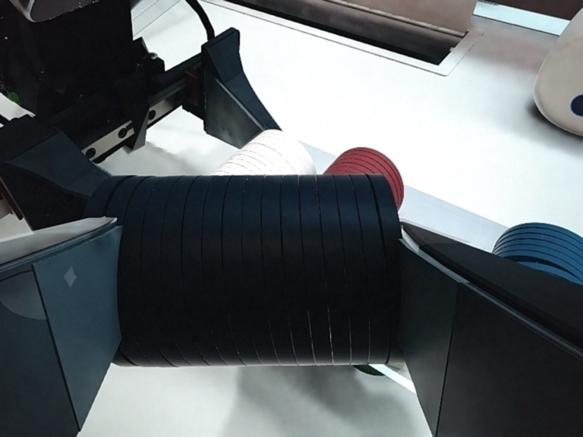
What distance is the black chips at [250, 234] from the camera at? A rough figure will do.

7 cm

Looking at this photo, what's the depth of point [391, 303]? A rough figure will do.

7 cm

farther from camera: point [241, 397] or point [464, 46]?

point [464, 46]

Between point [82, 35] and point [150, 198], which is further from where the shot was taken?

point [82, 35]

